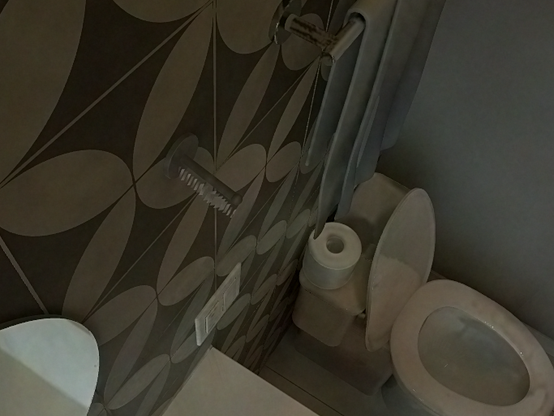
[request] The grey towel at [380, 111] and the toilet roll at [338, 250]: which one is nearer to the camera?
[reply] the grey towel
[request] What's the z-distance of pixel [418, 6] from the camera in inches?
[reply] 27.5 inches
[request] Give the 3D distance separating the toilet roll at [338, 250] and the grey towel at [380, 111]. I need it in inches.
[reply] 21.0 inches
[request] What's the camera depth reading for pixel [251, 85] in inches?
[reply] 23.5 inches
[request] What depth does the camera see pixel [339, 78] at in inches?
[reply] 27.0 inches
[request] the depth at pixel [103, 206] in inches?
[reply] 18.2 inches
